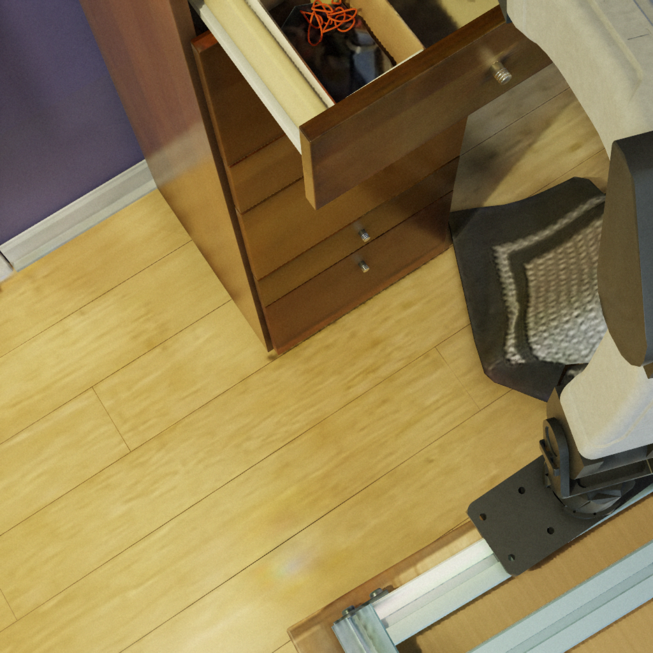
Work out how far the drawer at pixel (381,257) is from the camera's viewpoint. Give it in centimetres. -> 172cm
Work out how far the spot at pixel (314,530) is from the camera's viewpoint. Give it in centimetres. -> 176cm
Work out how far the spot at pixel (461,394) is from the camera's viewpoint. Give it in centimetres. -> 183cm
